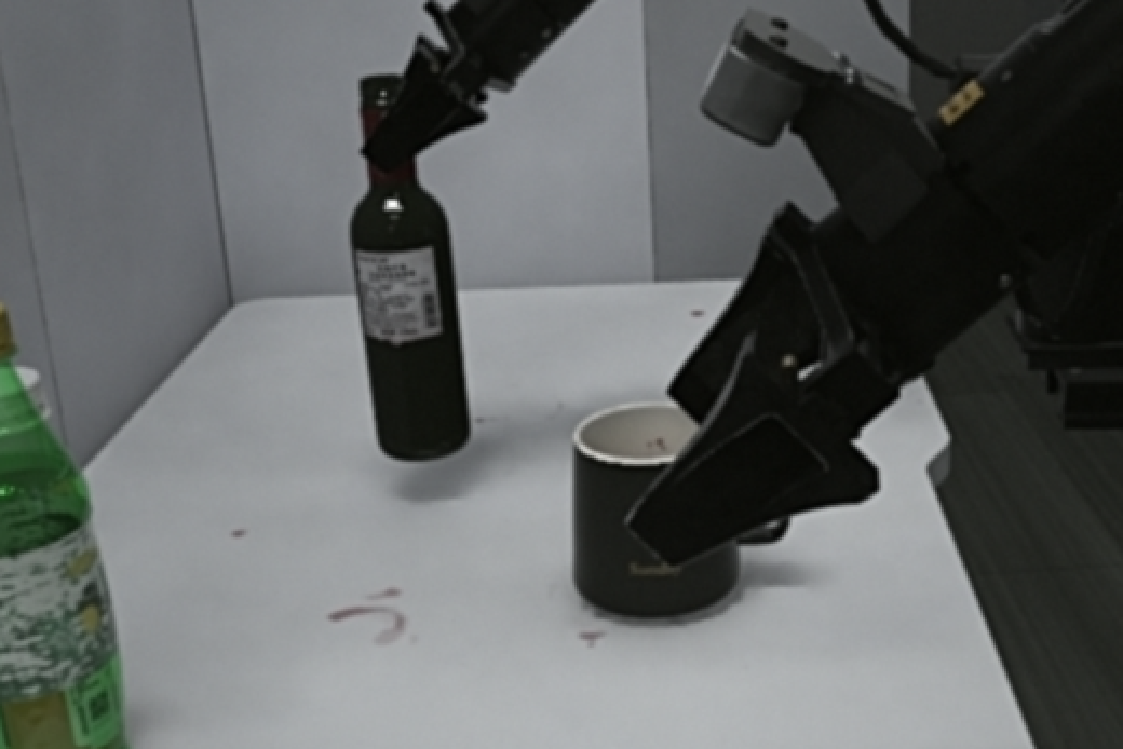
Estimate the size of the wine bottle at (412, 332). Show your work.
Actual size ≈ 18.2 cm
Edges: (392, 172), (428, 461)
Size in the image = sqrt((428 - 392)^2 + (461 - 172)^2) = 291 px
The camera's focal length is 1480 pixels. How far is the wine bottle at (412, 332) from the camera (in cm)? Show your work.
Distance from the camera = focal length * actual size / size in the image = 1480 * 18.2 / 291 = 92.6 cm
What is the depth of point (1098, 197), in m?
0.433
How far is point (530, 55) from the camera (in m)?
0.861
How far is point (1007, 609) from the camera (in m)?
2.252
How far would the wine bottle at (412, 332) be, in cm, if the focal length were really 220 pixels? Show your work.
Distance from the camera = focal length * actual size / size in the image = 220 * 18.2 / 291 = 13.8 cm
